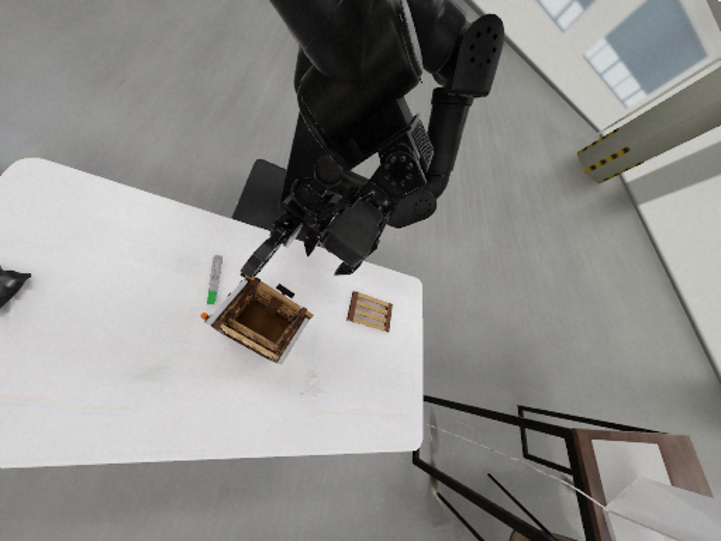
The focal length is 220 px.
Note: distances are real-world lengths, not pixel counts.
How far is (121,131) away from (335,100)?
187.6 cm

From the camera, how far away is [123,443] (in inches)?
17.66

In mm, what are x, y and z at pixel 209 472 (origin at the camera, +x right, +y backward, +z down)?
(-698, -1014, 931)

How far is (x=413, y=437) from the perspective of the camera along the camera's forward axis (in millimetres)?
720

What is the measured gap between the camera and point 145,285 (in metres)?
0.542

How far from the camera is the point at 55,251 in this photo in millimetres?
492

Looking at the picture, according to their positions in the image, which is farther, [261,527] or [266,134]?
[266,134]

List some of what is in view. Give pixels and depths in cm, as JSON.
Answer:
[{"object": "slatted wooden structure", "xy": [354, 300], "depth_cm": 76.6}, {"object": "slatted wooden container", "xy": [266, 314], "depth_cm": 58.9}]

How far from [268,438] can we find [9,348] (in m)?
0.537

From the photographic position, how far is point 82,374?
454 mm

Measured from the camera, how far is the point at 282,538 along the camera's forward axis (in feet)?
3.448

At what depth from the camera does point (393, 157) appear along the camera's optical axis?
0.217 m

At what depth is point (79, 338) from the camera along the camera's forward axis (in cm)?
46.7

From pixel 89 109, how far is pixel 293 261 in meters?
1.695

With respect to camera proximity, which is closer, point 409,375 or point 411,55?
point 411,55

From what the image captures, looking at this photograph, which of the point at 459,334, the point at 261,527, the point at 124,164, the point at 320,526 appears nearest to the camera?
the point at 261,527

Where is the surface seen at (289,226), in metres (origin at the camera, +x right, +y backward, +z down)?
(-0.171, -0.530, -0.107)

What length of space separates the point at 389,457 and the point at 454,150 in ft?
5.551
